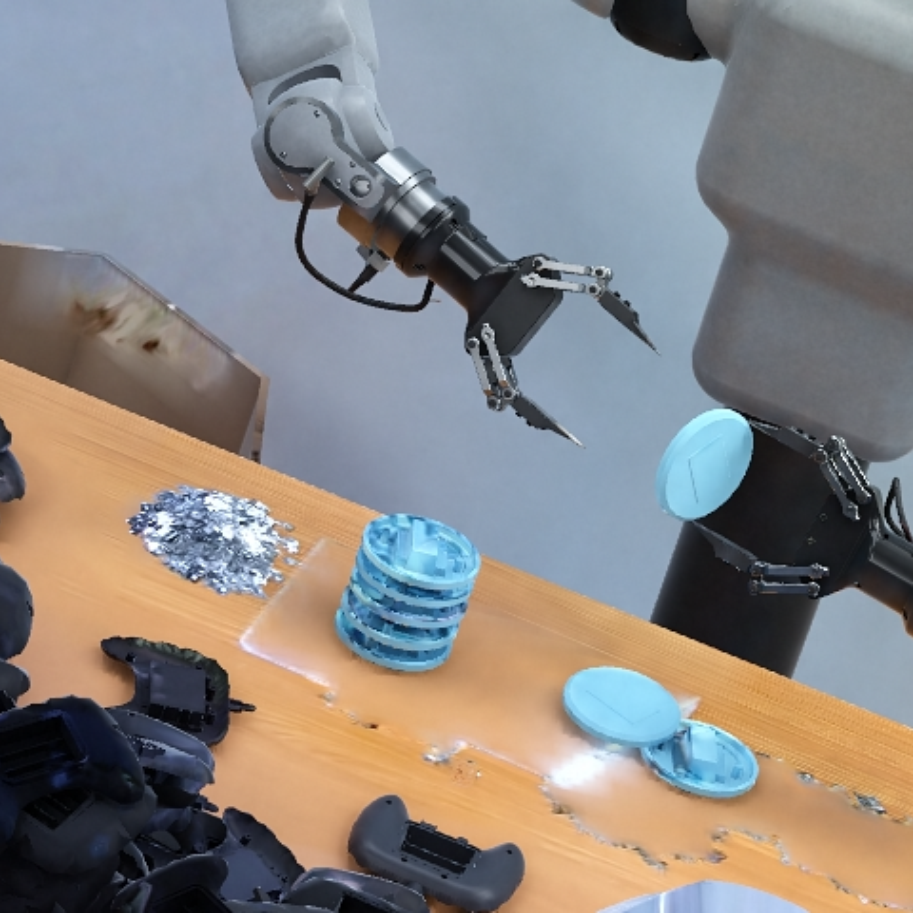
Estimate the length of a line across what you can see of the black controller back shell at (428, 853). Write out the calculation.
Actual size ≈ 12.3 cm
Opposite edges: (354, 822), (516, 890)
Size in pixels = √((516 − 354)² + (890 − 822)²) = 176 px
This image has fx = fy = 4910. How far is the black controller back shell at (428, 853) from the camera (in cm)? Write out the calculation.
Depth = focal length × actual size / size in pixels = 4910 × 12.3 / 176 = 343.1 cm
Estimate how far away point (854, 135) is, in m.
3.803
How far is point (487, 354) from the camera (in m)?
3.596
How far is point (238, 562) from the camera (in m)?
3.683
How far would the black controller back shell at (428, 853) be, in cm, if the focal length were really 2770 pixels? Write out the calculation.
Depth = focal length × actual size / size in pixels = 2770 × 12.3 / 176 = 193.6 cm
